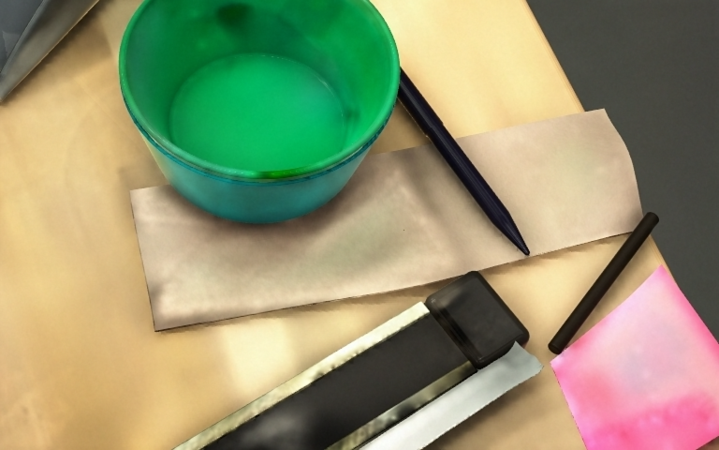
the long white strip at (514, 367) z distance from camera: 669 millimetres.
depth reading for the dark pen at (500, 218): 715 millimetres.
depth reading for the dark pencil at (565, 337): 693 millimetres.
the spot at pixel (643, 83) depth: 2030 millimetres.
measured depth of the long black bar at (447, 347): 678 millimetres.
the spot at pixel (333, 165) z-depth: 668 millimetres.
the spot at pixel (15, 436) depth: 654 millimetres.
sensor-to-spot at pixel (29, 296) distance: 686 millimetres.
